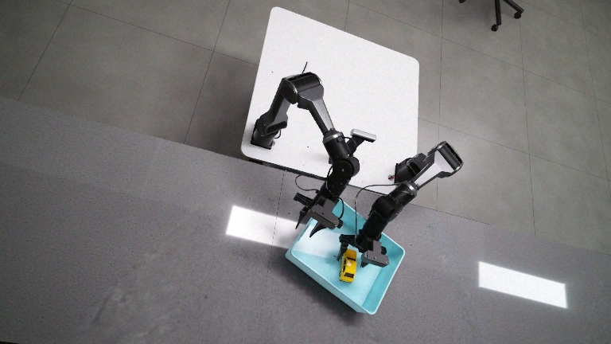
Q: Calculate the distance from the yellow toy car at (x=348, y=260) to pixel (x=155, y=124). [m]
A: 1.38 m
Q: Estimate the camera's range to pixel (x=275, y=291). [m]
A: 1.20 m
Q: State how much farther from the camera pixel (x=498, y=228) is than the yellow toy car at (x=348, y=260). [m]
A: 0.30 m
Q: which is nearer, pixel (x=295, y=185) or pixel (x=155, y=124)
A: pixel (x=295, y=185)
